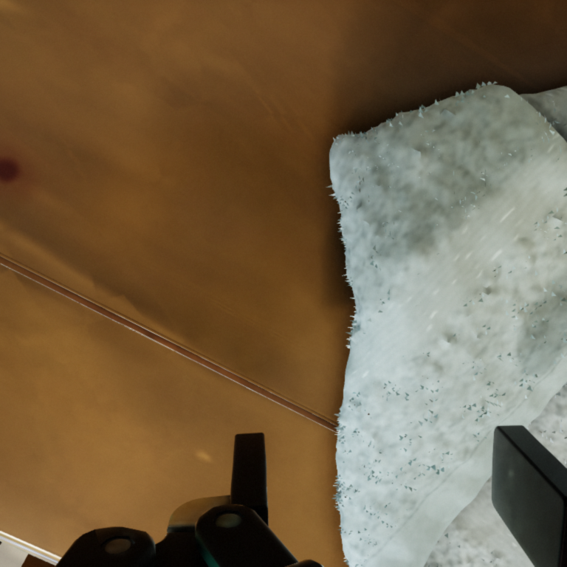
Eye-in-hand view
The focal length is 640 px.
Question: Is the spot at x=196, y=33 less than 10 centimeters out from the lens?
Answer: No.

Question: Tell which is farther away: the spot at x=412, y=46 or the spot at x=94, y=538.
Answer: The spot at x=412, y=46.

Question: Quick one: depth of the spot at x=1, y=378?
Answer: 19.5 centimeters.

Question: Where along the depth axis is the spot at x=235, y=128, counting from the camera?
Answer: 18.5 centimeters.

Question: The spot at x=1, y=378 to the spot at x=412, y=46, how far?
Answer: 15.6 centimeters.

Question: Could you estimate how far the spot at x=505, y=40 is from the camera?
Answer: 18.5 centimeters.

